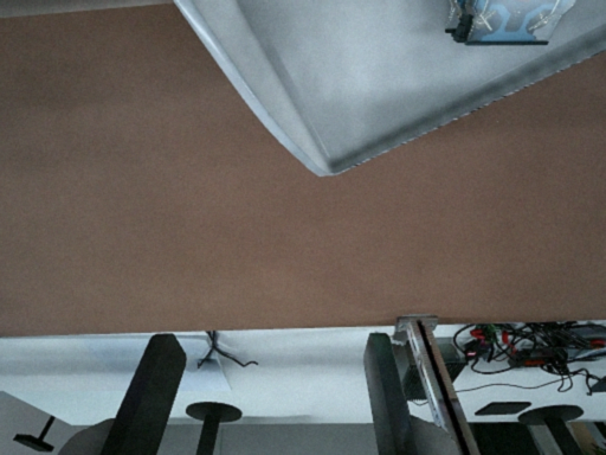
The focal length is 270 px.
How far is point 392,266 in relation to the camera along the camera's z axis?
0.466 m

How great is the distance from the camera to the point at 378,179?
0.359 meters

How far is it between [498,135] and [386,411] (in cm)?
35.6

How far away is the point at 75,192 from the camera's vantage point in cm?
37.7

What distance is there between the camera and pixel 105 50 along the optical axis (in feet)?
0.884

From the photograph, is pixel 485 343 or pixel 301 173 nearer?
pixel 301 173

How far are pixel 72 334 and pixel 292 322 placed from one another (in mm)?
511

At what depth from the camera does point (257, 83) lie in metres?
0.108

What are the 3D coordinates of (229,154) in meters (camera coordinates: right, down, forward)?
(-0.092, -0.091, 0.339)

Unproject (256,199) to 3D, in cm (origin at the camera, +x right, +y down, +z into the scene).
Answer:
(-6.6, -3.9, 38.1)

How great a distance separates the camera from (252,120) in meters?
0.312

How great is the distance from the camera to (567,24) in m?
0.128

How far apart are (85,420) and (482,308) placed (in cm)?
145.2

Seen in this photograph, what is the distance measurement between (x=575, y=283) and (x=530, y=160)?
1.040 ft

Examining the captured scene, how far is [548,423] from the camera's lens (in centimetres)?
94.7

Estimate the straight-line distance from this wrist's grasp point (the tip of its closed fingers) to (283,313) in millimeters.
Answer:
473

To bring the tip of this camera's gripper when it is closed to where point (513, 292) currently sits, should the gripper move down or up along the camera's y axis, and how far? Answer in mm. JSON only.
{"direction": "down", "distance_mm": 81}

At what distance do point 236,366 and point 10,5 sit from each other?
83.2 cm

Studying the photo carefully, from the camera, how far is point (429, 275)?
0.481 metres

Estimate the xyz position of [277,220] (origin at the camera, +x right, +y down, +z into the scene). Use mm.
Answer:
(-38, -10, 406)

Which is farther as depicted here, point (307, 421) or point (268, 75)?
point (307, 421)

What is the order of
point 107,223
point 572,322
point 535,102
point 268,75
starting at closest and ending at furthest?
point 268,75, point 535,102, point 107,223, point 572,322

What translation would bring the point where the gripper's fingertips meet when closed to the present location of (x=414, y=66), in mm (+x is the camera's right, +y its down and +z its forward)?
(71, -124, 33)

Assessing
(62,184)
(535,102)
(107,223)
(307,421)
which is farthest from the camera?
(307,421)

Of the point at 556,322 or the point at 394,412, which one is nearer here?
the point at 394,412

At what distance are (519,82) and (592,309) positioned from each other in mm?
660

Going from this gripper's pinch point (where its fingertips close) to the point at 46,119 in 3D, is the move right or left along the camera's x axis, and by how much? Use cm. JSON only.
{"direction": "left", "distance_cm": 28.3}
